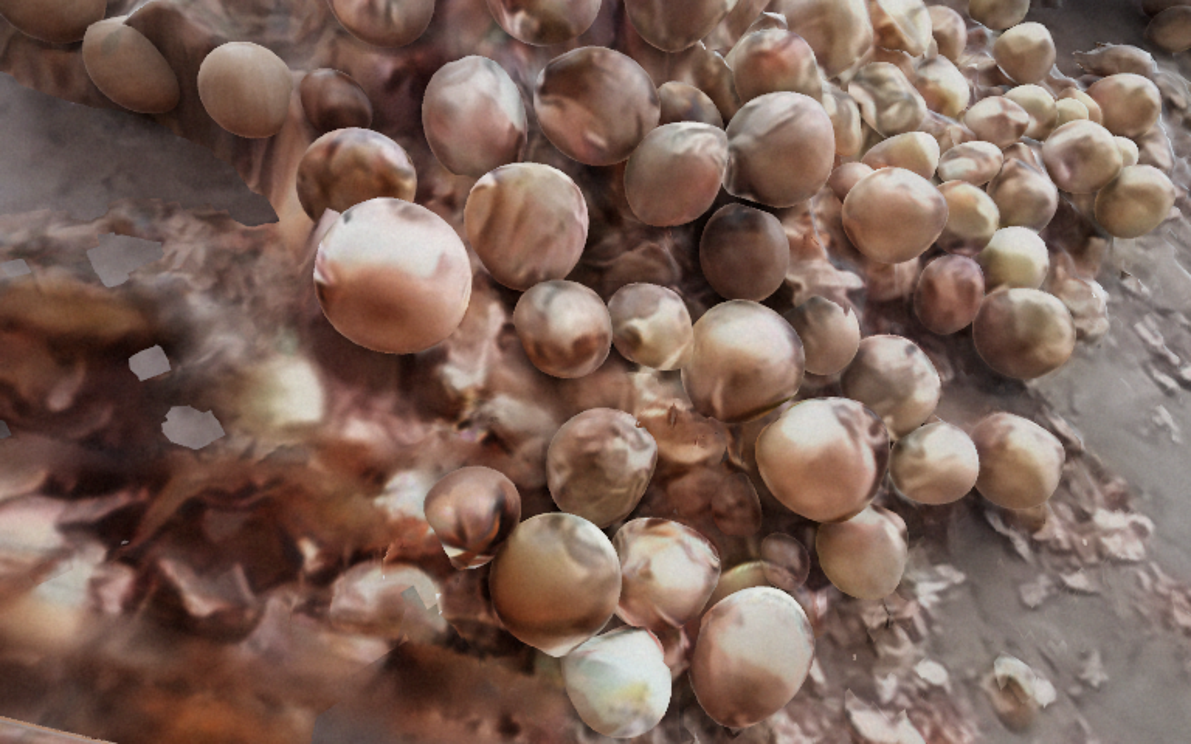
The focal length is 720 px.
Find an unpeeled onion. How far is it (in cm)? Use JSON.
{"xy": [473, 106], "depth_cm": 47.2}
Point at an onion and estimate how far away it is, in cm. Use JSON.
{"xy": [1025, 484], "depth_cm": 58.5}
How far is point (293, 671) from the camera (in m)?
0.403
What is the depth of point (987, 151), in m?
0.690
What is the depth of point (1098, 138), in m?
0.749
